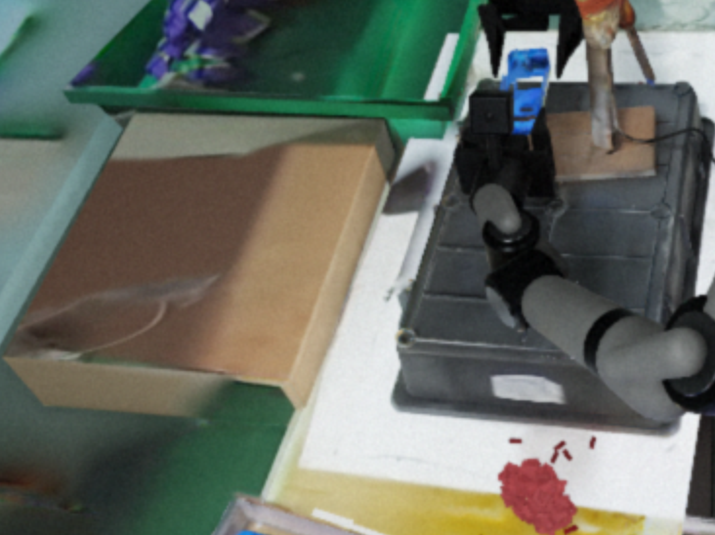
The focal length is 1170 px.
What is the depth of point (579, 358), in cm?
99.1
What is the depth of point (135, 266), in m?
1.391
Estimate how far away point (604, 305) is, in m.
0.990
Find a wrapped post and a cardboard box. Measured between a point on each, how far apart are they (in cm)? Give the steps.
Wrapped post: pixel (573, 147), depth ≈ 132.5 cm
Cardboard box: pixel (268, 202), depth ≈ 141.9 cm
Difference in the image plane ≈ 36.8 cm
Depth difference = 141.9 - 132.5 = 9.4 cm
Distance = √(difference in the image plane² + depth difference²) = √(36.8² + 9.4²) = 38.0 cm
